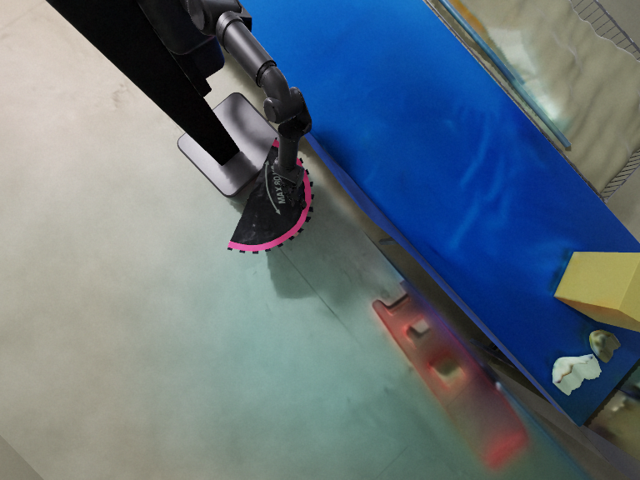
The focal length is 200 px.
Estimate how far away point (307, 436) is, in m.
1.715
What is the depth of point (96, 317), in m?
1.645
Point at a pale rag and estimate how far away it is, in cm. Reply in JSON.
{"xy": [567, 381], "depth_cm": 109.2}
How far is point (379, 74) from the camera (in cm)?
112.5
